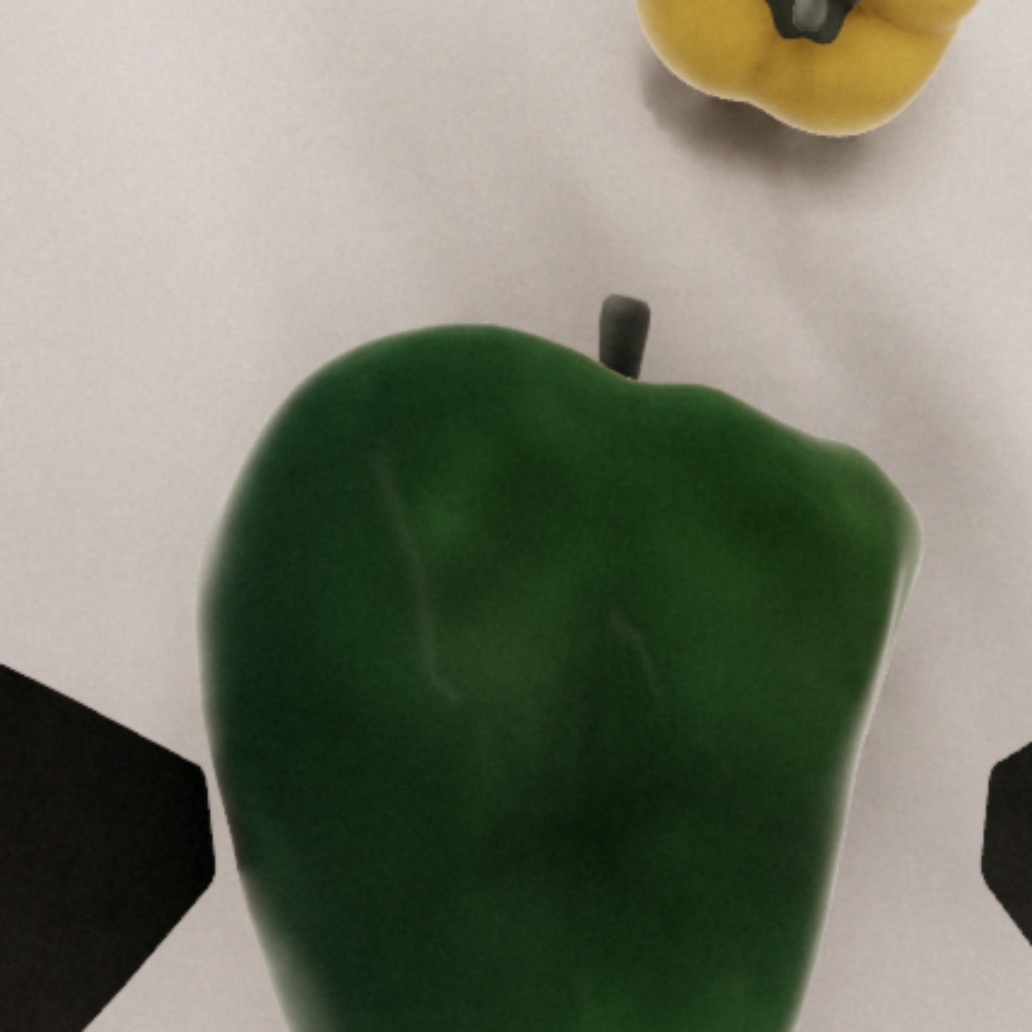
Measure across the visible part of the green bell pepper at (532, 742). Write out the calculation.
True span ≈ 6.2 cm
Opposite edges: (196, 655), (845, 824)
Span in the image = sqrt((845 - 196)^2 + (824 - 655)^2) = 671 px
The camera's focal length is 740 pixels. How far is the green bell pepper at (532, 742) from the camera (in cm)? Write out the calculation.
Depth = focal length * true span / span in the image = 740 * 6.2 / 671 = 6.8 cm
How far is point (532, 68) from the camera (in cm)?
17.1
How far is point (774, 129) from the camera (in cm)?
17.3
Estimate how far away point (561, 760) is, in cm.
6.5
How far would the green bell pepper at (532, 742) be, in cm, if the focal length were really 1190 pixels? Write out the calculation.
Depth = focal length * true span / span in the image = 1190 * 6.2 / 671 = 11.0 cm
